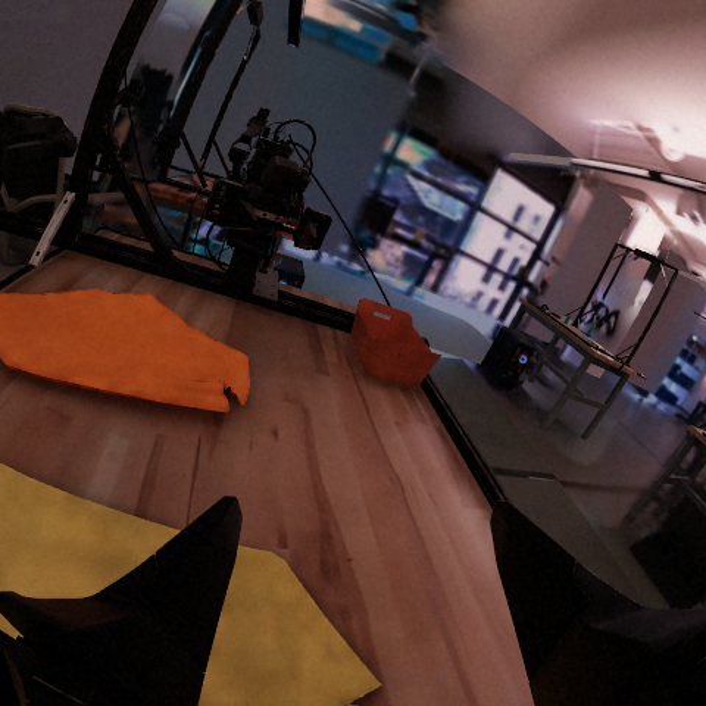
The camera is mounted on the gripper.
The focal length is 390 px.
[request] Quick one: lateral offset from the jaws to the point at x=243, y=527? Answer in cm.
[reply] 10.8 centimeters left.
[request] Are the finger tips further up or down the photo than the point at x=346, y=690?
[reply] Up.
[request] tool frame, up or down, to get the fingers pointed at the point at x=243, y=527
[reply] Down.
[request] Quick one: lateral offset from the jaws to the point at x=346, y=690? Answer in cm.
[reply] 1.7 centimeters left.
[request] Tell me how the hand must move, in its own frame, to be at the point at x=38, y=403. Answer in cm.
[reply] 32.4 centimeters left / 5.9 centimeters down / 15.0 centimeters forward.
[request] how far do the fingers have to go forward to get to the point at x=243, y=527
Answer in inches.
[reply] 5.1 inches.
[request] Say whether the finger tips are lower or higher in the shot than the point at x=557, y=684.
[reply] Higher.
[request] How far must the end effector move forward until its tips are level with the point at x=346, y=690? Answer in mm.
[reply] 7 millimeters.
